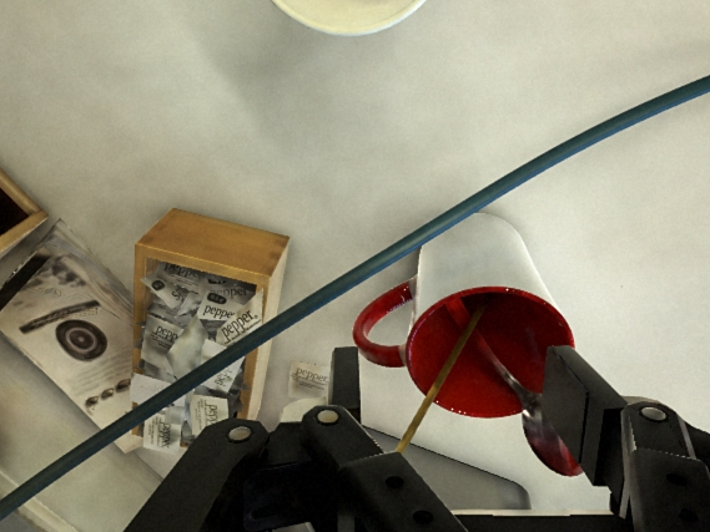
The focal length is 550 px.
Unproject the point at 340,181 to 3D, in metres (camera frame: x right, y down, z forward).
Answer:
(-0.011, -0.058, 0.381)

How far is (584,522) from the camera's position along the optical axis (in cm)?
9.3

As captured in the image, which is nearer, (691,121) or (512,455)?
(691,121)

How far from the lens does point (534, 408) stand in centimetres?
31.0

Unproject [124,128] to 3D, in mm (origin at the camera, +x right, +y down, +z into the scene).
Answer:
(-159, -95, 379)

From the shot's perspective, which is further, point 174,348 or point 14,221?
point 14,221

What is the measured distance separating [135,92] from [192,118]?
0.04 meters

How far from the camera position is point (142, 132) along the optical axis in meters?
0.38

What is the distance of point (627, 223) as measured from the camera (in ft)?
1.23

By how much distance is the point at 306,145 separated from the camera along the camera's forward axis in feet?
1.22

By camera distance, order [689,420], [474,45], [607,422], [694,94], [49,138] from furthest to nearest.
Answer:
[689,420] > [49,138] > [474,45] > [694,94] > [607,422]

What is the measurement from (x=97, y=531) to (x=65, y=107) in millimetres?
352

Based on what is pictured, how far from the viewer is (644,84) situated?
33.2 centimetres

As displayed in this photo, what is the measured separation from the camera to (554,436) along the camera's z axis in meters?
0.30

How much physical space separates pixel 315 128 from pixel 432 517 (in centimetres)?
31.4

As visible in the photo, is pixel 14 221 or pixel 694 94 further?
pixel 14 221

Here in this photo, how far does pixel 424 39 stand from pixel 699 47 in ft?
0.51

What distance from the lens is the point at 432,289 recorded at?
12.09 inches

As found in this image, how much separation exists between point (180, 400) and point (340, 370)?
28.2cm

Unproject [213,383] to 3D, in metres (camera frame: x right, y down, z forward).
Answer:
(-0.098, 0.081, 0.378)

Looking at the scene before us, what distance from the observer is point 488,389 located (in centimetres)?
33.5

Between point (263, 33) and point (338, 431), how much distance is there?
0.29 m

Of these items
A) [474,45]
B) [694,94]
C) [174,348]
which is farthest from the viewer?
[174,348]
